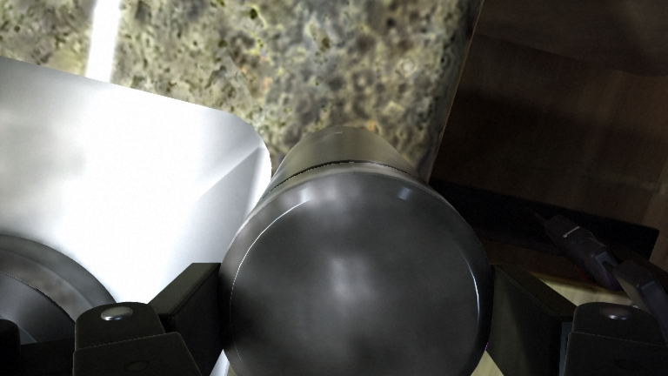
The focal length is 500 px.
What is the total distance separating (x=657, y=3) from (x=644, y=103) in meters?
0.72

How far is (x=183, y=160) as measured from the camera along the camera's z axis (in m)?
0.45

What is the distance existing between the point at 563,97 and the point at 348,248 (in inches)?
45.67

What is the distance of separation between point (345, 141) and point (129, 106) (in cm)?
32.8

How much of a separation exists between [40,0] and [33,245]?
260 mm

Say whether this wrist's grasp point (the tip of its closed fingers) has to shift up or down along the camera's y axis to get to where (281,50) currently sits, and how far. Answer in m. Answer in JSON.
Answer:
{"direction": "up", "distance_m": 0.106}

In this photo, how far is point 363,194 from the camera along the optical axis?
0.11m

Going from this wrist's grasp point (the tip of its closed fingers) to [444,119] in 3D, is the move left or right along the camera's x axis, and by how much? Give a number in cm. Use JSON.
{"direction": "right", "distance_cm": 6.0}

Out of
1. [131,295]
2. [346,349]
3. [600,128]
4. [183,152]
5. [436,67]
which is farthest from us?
[600,128]

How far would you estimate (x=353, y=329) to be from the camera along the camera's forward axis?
0.378 feet

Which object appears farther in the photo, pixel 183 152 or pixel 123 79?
pixel 183 152

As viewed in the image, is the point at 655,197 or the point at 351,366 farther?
the point at 655,197

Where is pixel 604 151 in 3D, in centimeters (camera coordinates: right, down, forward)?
(62.7, -8.4, 115.2)

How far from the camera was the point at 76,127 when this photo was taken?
0.44 meters

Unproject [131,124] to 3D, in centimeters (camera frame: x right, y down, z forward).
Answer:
(-17.9, -5.6, 44.0)

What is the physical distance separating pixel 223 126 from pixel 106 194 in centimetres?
12.7

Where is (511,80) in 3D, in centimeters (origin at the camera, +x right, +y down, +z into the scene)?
(39.9, -24.2, 111.9)

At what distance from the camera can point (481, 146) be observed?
1.15 m

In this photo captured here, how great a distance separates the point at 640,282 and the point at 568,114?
0.89 m

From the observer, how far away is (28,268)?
1.395 feet

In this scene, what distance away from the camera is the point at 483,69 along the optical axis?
111.4 centimetres

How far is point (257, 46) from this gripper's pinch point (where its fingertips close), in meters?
0.19

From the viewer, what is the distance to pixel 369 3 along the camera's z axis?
277 millimetres

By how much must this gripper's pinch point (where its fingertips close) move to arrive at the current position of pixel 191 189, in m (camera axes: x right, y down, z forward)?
(-0.135, -0.027, 0.322)

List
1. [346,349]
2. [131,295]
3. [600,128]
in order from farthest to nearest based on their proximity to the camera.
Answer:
[600,128]
[131,295]
[346,349]

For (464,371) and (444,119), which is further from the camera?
(444,119)

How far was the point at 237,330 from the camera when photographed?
115 millimetres
